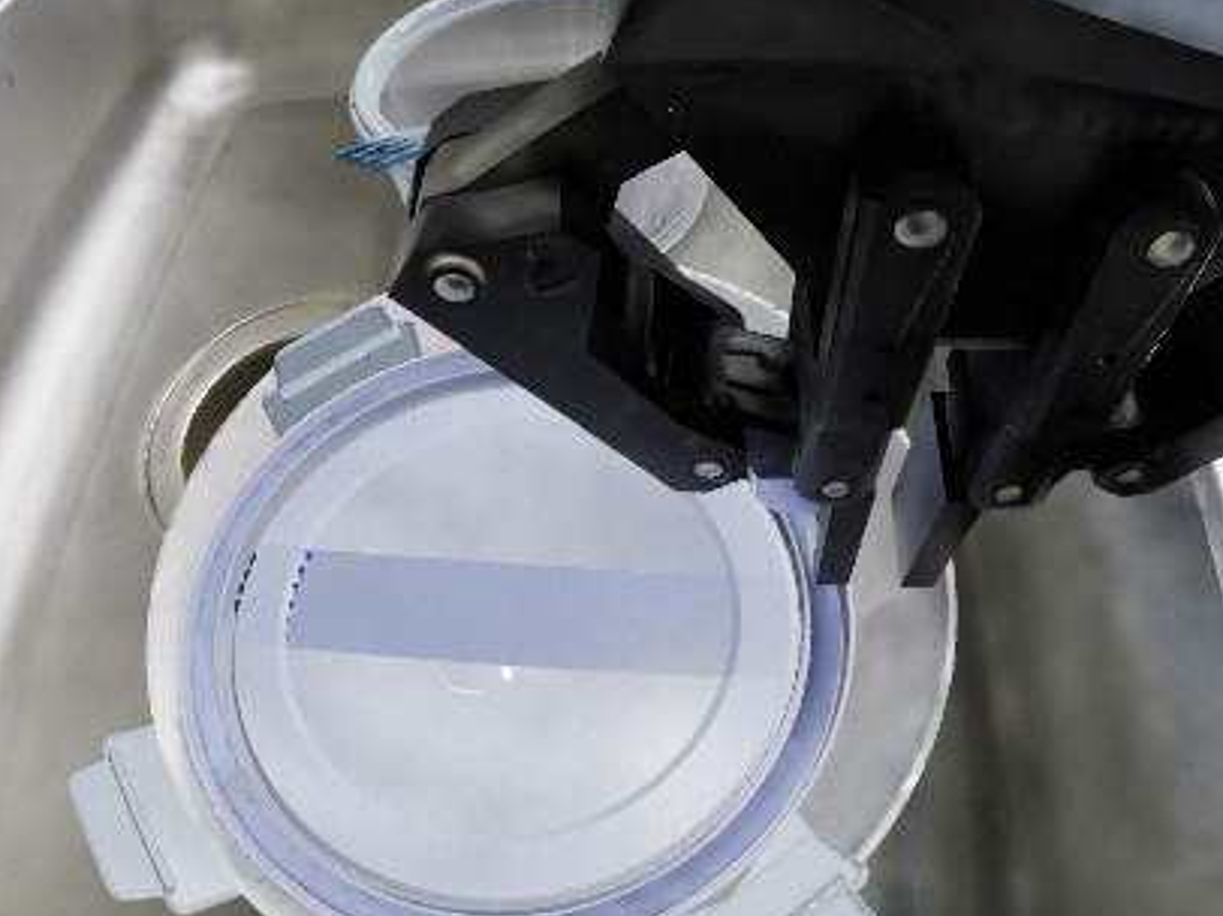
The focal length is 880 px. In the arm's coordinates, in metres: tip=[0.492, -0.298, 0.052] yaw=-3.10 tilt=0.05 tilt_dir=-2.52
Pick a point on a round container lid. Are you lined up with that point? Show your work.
Round container lid: pixel (664, 724)
Going straight down, the gripper lands at: (834, 619)
Gap right in the image ≈ -0.040 m
Gap up in the image ≈ -0.031 m
Image right, in the arm's axes = (cos(yaw), sin(yaw)) = (cos(-3.10), sin(-3.10)) = (-0.999, -0.042)
Image up, in the arm's axes = (-sin(yaw), cos(yaw)) = (0.042, -0.999)
Move = gap right * image right + gap up * image up = -0.040 * (-0.999, -0.042) + (-0.031) * (0.042, -0.999) = (0.039, 0.033) m
New position = tip + move = (0.492, -0.298) + (0.039, 0.033) = (0.531, -0.265) m
Distance to move = sqrt(0.039^2 + 0.033^2) = 0.051 m
Lined up (within 0.02 m)? 0.051 >= 0.02, so no
